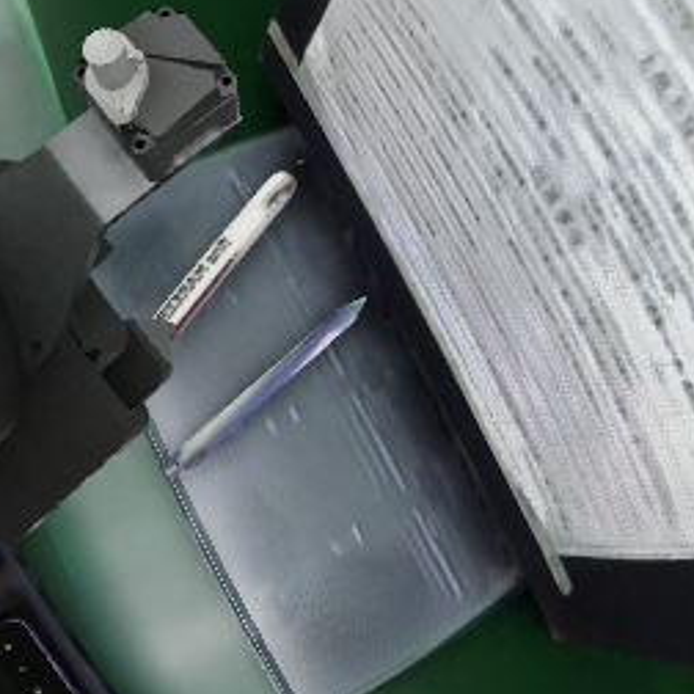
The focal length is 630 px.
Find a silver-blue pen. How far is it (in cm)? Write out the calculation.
Pixel: (326, 334)
Edge pixels: (168, 474), (366, 301)
Size in pixels = √((366 - 168)² + (474 - 301)²) = 263 px
Actual size ≈ 14.3 cm
Distance from the camera = focal length × actual size / size in pixels = 630 × 14.3 / 263 = 34.3 cm
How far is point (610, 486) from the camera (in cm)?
23.6
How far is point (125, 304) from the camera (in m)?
0.33
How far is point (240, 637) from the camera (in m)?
0.30
